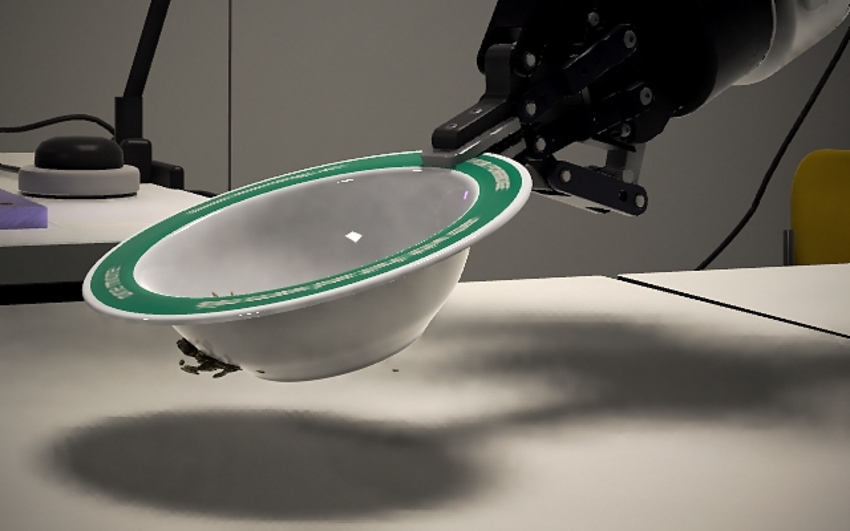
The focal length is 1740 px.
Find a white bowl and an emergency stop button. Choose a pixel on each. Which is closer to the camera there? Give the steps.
White bowl: pixel (393, 225), depth ≈ 68.3 cm
Emergency stop button: pixel (88, 157), depth ≈ 133.8 cm
Compare the depths: 68.3 < 133.8
Closer to the camera: white bowl
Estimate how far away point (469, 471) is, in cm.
60.6
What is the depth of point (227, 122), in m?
2.616
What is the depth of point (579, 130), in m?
0.703
